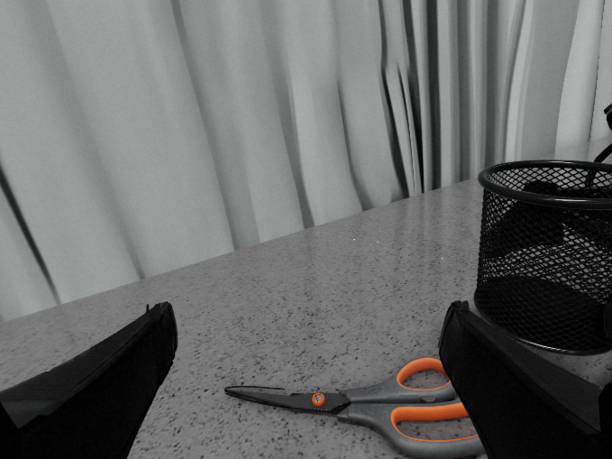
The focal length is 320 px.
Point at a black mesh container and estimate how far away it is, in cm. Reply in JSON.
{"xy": [553, 323], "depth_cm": 20.9}
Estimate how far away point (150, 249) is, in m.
0.526
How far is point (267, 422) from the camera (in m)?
0.242
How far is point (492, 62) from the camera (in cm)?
78.8
